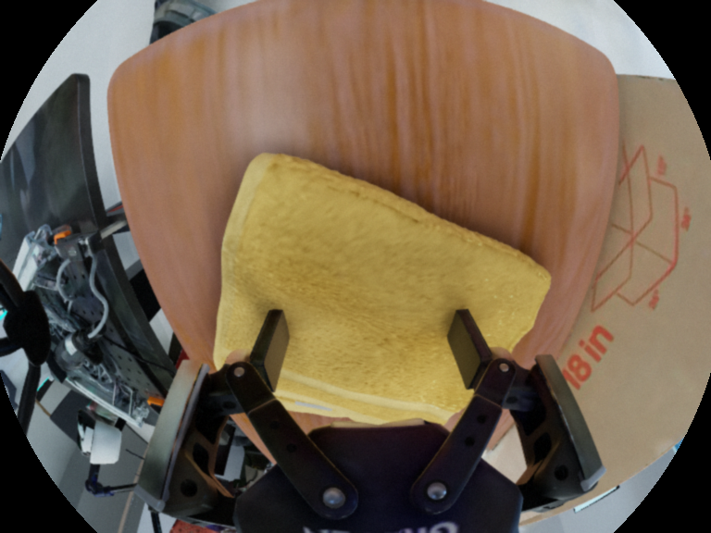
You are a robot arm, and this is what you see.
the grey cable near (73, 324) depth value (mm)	191
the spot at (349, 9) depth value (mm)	73
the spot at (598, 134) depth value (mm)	94
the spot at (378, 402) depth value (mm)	160
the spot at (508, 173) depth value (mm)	111
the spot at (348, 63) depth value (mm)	87
